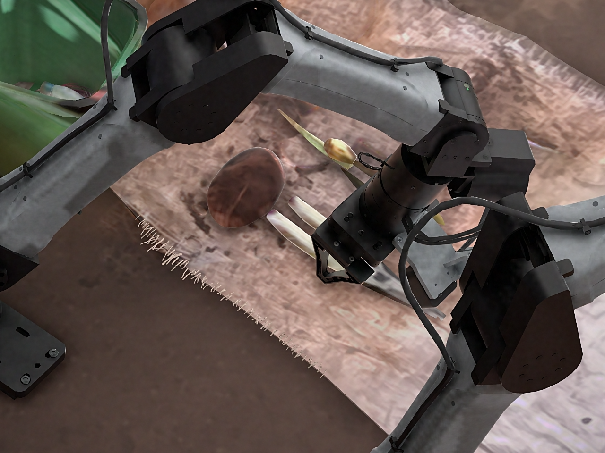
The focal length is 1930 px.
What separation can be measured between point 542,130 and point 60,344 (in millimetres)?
589

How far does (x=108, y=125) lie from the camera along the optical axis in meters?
1.619

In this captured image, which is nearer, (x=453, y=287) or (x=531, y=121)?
(x=453, y=287)

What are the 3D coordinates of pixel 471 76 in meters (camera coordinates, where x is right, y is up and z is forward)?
(0.183, 0.163, 2.091)

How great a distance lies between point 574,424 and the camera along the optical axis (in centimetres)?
182.9

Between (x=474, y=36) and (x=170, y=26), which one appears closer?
(x=170, y=26)

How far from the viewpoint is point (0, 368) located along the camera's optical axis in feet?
5.817

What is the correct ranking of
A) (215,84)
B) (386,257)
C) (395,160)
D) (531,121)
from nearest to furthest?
(215,84)
(395,160)
(386,257)
(531,121)

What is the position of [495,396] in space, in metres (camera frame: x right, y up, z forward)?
(0.144, -0.127, 1.443)

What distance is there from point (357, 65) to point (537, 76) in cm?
53.1

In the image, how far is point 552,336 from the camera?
136.4 centimetres

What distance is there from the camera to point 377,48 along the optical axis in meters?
2.110

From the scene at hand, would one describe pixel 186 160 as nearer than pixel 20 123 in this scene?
No

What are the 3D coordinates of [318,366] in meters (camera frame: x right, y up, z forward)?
(0.016, -0.134, 1.836)

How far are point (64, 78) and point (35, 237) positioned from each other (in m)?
0.348

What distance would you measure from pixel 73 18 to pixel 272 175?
0.254 metres

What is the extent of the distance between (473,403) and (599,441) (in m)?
0.407

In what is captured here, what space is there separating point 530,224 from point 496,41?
800 mm

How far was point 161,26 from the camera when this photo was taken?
160.8 cm

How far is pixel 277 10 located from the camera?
159.0 cm

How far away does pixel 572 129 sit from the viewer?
2067 millimetres

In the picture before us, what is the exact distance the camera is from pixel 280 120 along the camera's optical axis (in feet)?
6.657

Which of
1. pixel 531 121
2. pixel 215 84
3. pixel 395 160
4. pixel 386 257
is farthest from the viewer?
pixel 531 121
